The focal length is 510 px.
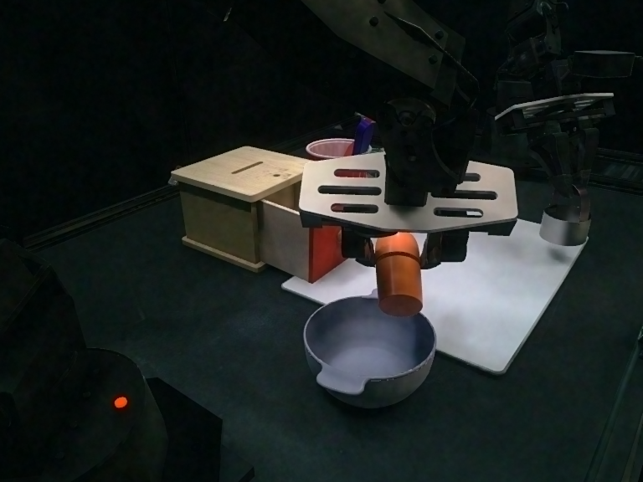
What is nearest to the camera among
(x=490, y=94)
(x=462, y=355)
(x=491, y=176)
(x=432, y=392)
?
(x=491, y=176)

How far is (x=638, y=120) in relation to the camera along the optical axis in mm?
1026

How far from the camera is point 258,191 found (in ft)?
2.029

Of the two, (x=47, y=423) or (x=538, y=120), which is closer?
(x=47, y=423)

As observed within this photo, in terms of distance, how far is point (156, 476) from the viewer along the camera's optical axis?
34.6cm

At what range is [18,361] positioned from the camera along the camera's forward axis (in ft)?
0.898

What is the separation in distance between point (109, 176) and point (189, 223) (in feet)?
0.675

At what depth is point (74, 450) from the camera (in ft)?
0.959

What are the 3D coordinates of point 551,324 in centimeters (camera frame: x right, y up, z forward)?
(24.9, -9.0, 55.3)

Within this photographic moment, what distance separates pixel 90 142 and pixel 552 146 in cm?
65.0

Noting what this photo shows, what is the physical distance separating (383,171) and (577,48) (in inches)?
35.66

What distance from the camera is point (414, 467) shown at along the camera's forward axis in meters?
0.394

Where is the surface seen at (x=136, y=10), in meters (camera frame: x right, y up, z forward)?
(-0.284, 0.353, 0.782)

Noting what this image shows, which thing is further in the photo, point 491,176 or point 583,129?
point 583,129

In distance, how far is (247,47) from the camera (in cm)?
98.5

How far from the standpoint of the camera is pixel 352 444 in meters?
0.414

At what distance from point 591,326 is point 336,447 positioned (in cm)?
31.8
